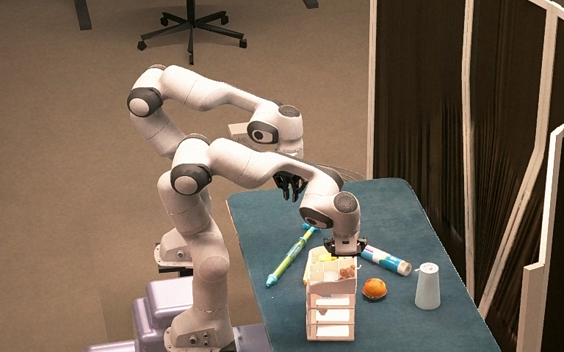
Input: For the surface at (x=228, y=152) and the surface at (x=438, y=160), which is farther from the camera? Format: JSON
Output: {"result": "surface at (x=438, y=160)"}
Input: How far does the camera sit from the pale blue container at (x=429, y=280)? Report lengths in meters. A rough figure will do. Format: JSON
Output: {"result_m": 4.6}
Input: Please determine whether the surface at (x=443, y=87) is closer to the camera than the surface at (x=324, y=268). Format: JSON
Output: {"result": false}
Input: How much distance separates the camera from the surface at (x=402, y=173)? Report lengths in meters. A rough figure will do. Format: JSON
Output: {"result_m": 5.8}
Input: Could you work out the distance between the surface at (x=443, y=87) and the pale blue container at (x=429, y=280)? Report lengths in meters. A rough figure will do. Format: JSON
Output: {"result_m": 1.0}
Input: From the camera, how far is the surface at (x=446, y=189)? Report lengths in meters. A rough figure will do. Format: JSON
Output: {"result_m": 5.6}
Input: What's the depth of the surface at (x=459, y=240) in this frame? Report lengths in meters. A rough figure will do. Format: JSON
Output: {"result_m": 5.7}
